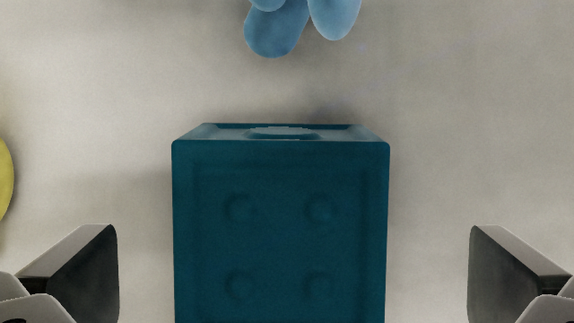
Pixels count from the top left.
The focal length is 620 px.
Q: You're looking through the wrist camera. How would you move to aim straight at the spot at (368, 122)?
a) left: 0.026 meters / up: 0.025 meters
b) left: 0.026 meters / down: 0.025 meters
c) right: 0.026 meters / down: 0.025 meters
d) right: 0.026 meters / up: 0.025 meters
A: d) right: 0.026 meters / up: 0.025 meters
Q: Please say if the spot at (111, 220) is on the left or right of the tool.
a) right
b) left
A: b) left
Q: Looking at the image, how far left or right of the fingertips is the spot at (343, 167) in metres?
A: Right: 0.013 meters
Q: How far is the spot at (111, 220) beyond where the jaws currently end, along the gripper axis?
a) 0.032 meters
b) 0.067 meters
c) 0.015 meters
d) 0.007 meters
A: b) 0.067 meters
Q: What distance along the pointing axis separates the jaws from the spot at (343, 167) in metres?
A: 0.014 meters
